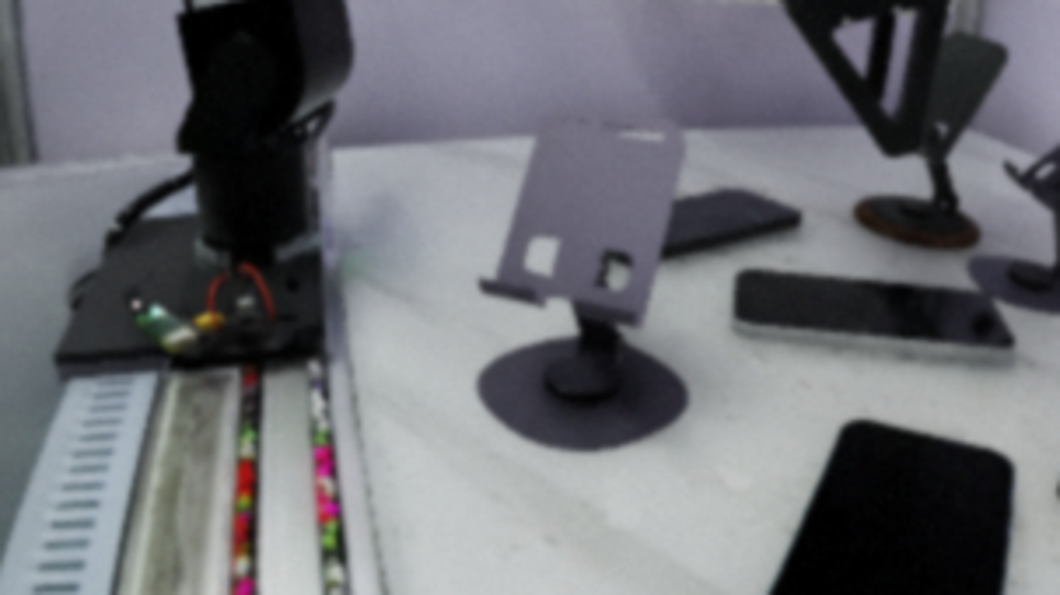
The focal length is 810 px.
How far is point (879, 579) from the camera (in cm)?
22.0
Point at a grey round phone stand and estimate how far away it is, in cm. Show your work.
Location: (631, 218)
Edge pixels: (582, 105), (582, 450)
Span in pixels = 450 - 105 = 345 px
Real span ≈ 13.3 cm
Distance = focal length × real span / span in pixels = 810 × 13.3 / 345 = 31.2 cm
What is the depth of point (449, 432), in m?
0.305
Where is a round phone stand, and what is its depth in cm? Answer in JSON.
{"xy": [963, 64], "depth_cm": 49.2}
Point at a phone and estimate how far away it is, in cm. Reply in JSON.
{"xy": [893, 316], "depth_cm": 38.1}
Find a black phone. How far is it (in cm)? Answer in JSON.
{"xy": [876, 551], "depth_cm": 23.1}
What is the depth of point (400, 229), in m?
0.497
